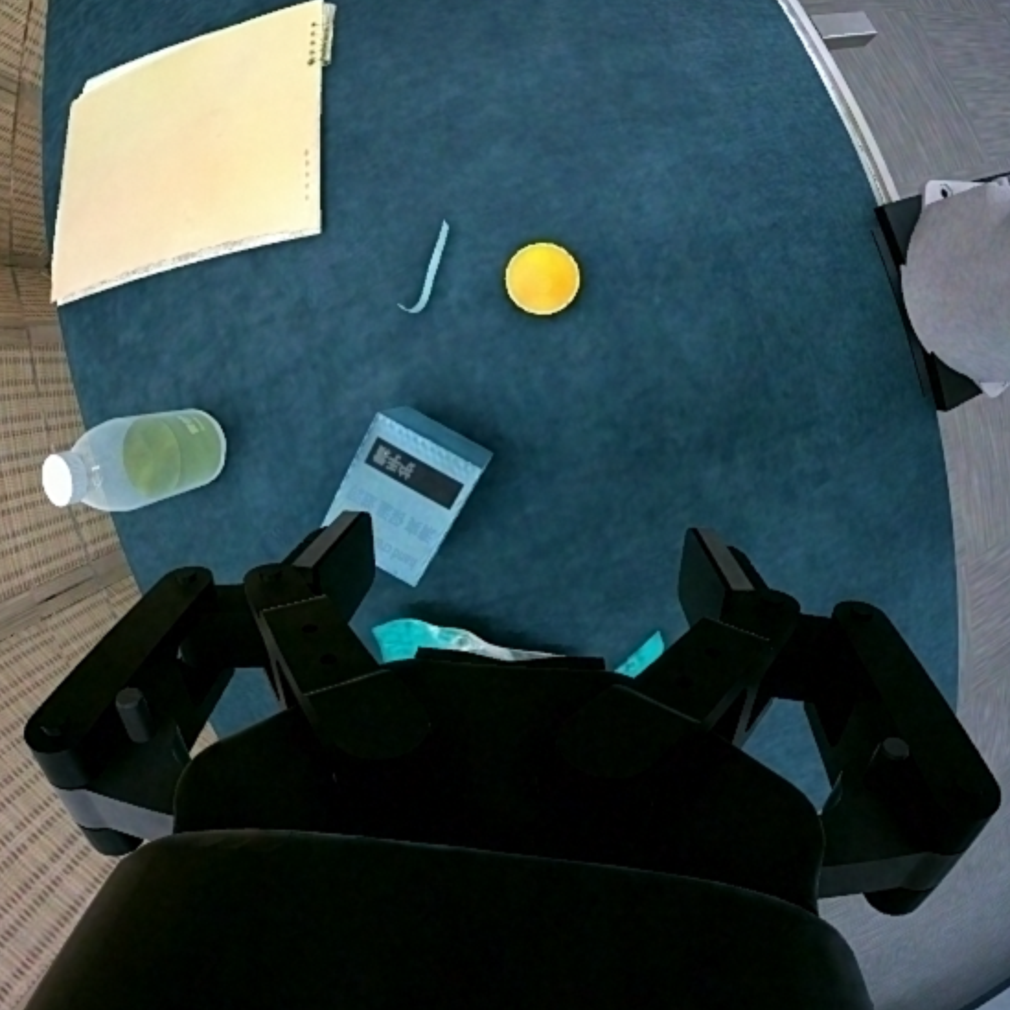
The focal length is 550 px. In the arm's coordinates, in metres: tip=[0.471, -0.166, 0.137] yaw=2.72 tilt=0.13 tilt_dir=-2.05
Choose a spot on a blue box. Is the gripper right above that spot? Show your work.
Blue box: pixel (405, 508)
Going straight down, the gripper lands at: (538, 444)
Error right in the image ≈ -0.076 m
Error up in the image ≈ -0.033 m
Image right, in the arm's axes = (cos(yaw), sin(yaw)) = (cos(2.72), sin(2.72)) = (-0.912, 0.409)
Image up, in the arm's axes = (-sin(yaw), cos(yaw)) = (-0.409, -0.912)
Move = error right × image right + error up × image up = -0.076 × (-0.912, 0.409) + (-0.033) × (-0.409, -0.912) = (0.083, -0.001) m
Target = tip + move = (0.471, -0.166) + (0.083, -0.001) = (0.554, -0.167) m
Length of the move = √(0.083² + (-0.001)²) = 0.083 m
Lined up (within 0.02 m)? 0.083 ≥ 0.02, so no
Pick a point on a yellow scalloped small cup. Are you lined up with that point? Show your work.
Yellow scalloped small cup: pixel (541, 271)
Going straight down, the gripper lands at: (538, 444)
Error right in the image ≈ -0.003 m
Error up in the image ≈ 0.119 m
Image right, in the arm's axes = (cos(yaw), sin(yaw)) = (cos(2.72), sin(2.72)) = (-0.912, 0.409)
Image up, in the arm's axes = (-sin(yaw), cos(yaw)) = (-0.409, -0.912)
Move = error right × image right + error up × image up = -0.003 × (-0.912, 0.409) + 0.119 × (-0.409, -0.912) = (-0.046, -0.110) m
Target = tip + move = (0.471, -0.166) + (-0.046, -0.110) = (0.425, -0.276) m
Length of the move = √((-0.046)² + (-0.110)²) = 0.119 m
Lined up (within 0.02 m)? 0.119 ≥ 0.02, so no
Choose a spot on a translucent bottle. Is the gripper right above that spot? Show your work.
Translucent bottle: pixel (181, 453)
Going straight down, the gripper lands at: (538, 444)
Error right in the image ≈ -0.240 m
Error up in the image ≈ -0.009 m
Image right, in the arm's axes = (cos(yaw), sin(yaw)) = (cos(2.72), sin(2.72)) = (-0.912, 0.409)
Image up, in the arm's axes = (-sin(yaw), cos(yaw)) = (-0.409, -0.912)
Move = error right × image right + error up × image up = -0.240 × (-0.912, 0.409) + (-0.009) × (-0.409, -0.912) = (0.223, -0.090) m
Target = tip + move = (0.471, -0.166) + (0.223, -0.090) = (0.694, -0.256) m
Length of the move = √(0.223² + (-0.090)²) = 0.240 m
Lined up (within 0.02 m)? 0.240 ≥ 0.02, so no
